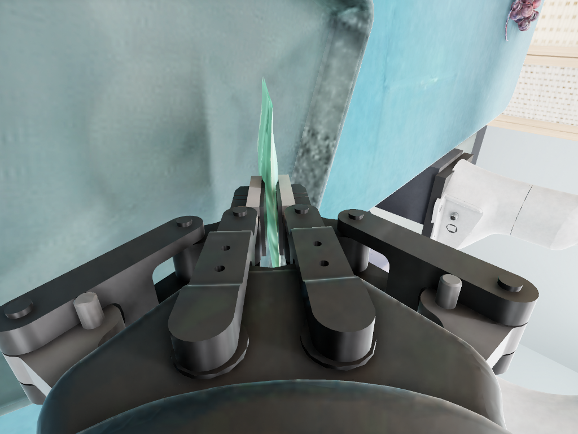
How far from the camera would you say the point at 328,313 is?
0.202ft

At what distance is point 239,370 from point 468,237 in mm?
761

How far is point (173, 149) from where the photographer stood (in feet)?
0.696

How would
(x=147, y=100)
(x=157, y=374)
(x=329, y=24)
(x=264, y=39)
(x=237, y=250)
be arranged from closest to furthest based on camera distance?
1. (x=157, y=374)
2. (x=237, y=250)
3. (x=147, y=100)
4. (x=264, y=39)
5. (x=329, y=24)

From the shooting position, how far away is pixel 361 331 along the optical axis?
5.8cm

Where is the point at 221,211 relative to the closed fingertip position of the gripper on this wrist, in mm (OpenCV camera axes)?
(-45, 3, 108)

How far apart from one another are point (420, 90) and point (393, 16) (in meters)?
0.143

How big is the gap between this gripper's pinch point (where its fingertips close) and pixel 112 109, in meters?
0.102

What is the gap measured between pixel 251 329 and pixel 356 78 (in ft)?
0.856

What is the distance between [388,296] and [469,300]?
0.022 metres

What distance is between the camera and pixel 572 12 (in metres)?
1.119

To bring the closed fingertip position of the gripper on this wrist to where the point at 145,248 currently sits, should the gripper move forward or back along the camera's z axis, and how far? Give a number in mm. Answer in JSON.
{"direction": "back", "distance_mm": 58}

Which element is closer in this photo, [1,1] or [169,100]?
[1,1]

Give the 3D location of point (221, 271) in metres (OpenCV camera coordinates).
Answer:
(-0.016, 0.013, 0.078)

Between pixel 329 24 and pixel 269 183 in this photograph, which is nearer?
pixel 269 183

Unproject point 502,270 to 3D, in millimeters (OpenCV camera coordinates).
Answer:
(54, 14, 84)

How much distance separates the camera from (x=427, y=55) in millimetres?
446

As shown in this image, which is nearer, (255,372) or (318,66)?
(255,372)

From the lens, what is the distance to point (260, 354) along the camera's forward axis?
6.4cm

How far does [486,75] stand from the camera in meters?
0.685

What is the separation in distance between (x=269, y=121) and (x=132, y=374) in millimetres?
95

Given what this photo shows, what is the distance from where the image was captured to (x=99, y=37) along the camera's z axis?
0.530 ft

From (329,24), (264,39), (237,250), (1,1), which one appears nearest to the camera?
(237,250)

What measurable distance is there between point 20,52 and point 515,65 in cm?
104.1

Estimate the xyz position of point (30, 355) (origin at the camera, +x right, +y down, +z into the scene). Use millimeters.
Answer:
(-56, 30, 72)

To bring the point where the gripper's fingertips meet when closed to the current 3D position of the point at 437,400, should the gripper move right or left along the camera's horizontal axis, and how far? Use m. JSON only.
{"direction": "right", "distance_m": 0.023}

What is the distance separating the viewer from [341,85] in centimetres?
28.2
